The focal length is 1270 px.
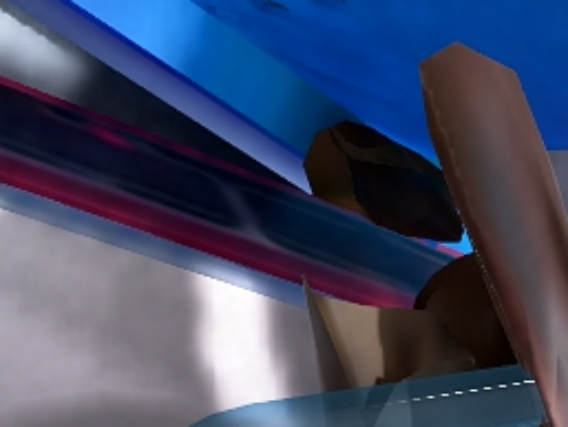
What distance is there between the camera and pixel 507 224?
5.74 inches

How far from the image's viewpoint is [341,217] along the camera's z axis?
324mm

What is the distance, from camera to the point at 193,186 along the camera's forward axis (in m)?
0.29

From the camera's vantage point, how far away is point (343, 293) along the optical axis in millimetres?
281

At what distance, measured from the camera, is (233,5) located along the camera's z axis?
29.0cm

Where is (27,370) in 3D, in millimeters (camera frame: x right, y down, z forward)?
(-43, 26, 211)

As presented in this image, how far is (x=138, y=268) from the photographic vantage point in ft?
0.72

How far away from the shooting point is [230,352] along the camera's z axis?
9.06 inches

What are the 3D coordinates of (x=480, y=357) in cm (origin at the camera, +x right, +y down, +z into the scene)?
(2.6, 1.9, 16.8)

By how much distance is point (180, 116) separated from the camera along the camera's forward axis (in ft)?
1.11

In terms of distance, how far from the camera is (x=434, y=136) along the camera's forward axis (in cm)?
14.9
